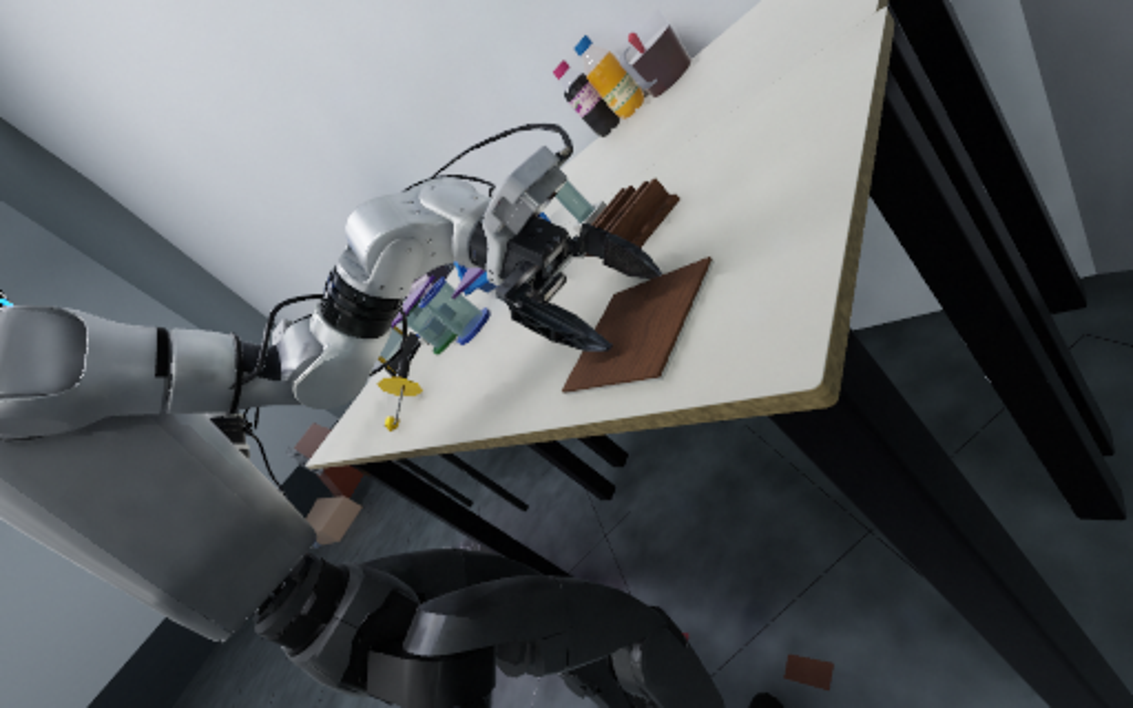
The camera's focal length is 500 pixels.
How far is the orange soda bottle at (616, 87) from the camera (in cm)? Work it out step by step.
Physical size ≈ 13.2 cm
Edges: (586, 50), (634, 108)
Size in pixels = √((634 − 586)² + (108 − 50)²) = 75 px
Distance from the camera = focal length × physical size ÷ size in pixels = 500 × 13.2 ÷ 75 = 88.0 cm
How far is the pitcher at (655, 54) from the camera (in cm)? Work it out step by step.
Physical size ≈ 10.1 cm
Edges: (633, 78), (676, 34)
Size in pixels = √((676 − 633)² + (78 − 34)²) = 62 px
Distance from the camera = focal length × physical size ÷ size in pixels = 500 × 10.1 ÷ 62 = 81.5 cm
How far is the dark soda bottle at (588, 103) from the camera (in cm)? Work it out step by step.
Physical size ≈ 13.8 cm
Edges: (564, 74), (612, 132)
Size in pixels = √((612 − 564)² + (132 − 74)²) = 75 px
Distance from the camera = focal length × physical size ÷ size in pixels = 500 × 13.8 ÷ 75 = 92.0 cm
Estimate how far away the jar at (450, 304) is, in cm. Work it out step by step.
Physical size ≈ 9.0 cm
Edges: (432, 287), (479, 331)
Size in pixels = √((479 − 432)² + (331 − 287)²) = 64 px
Distance from the camera = focal length × physical size ÷ size in pixels = 500 × 9.0 ÷ 64 = 70.3 cm
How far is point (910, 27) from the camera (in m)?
0.673
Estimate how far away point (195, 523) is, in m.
0.414
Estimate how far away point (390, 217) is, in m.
0.379
